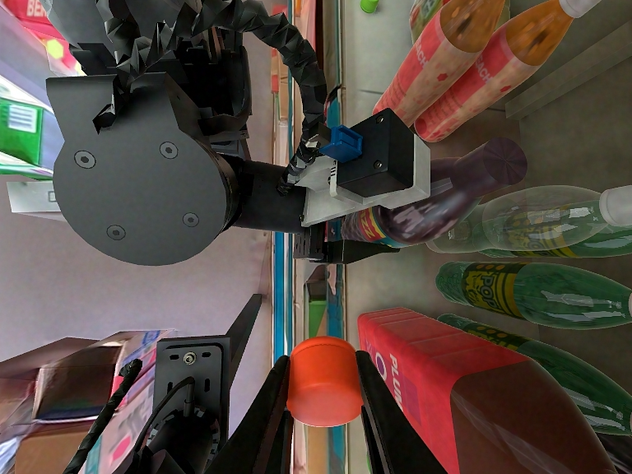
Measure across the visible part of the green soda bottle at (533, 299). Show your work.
True span ≈ 6.3 cm
Opposite edges: (529, 321), (541, 262)
Span in the image = sqrt((541 - 529)^2 + (321 - 262)^2) = 60 px
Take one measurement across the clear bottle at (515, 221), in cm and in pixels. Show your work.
True span ≈ 6.1 cm
Opposite edges: (513, 192), (518, 250)
Span in the image = sqrt((518 - 513)^2 + (250 - 192)^2) = 58 px
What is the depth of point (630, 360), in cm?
28.0
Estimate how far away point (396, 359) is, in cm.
21.1
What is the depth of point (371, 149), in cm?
9.5
